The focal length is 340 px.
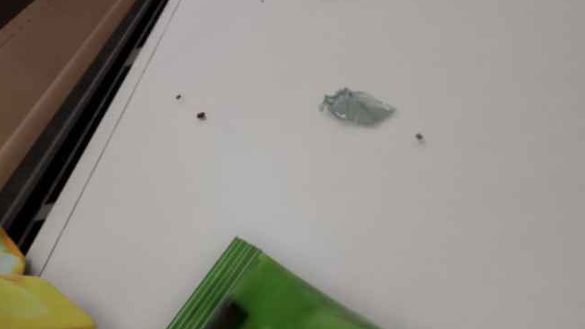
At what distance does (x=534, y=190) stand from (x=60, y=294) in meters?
0.140

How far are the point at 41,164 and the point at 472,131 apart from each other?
24.4cm

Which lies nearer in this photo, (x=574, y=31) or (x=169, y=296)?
(x=169, y=296)

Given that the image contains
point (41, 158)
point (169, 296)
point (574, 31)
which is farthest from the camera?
point (41, 158)

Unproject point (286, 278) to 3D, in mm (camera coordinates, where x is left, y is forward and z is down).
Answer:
(1, 76, 26)

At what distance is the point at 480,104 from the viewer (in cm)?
12.1

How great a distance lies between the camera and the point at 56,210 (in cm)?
16.0

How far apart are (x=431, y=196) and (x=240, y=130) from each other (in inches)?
3.41

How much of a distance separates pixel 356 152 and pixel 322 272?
1.82 inches

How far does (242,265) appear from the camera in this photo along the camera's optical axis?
92 mm

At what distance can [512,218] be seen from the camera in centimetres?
9.3

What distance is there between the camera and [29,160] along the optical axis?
215 mm

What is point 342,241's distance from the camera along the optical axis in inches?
4.07

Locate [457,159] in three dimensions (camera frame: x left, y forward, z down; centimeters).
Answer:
(-5.1, 11.0, -0.1)

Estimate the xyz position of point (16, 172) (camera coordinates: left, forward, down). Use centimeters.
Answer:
(17.0, 20.1, 0.5)

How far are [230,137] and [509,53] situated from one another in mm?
115

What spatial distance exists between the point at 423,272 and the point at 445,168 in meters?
0.035

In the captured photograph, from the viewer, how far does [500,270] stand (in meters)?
0.086

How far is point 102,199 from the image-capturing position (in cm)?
15.4

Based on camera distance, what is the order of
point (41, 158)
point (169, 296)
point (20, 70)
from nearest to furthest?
point (169, 296) < point (41, 158) < point (20, 70)

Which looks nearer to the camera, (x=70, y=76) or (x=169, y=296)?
(x=169, y=296)

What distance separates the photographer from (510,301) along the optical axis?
8.1 centimetres
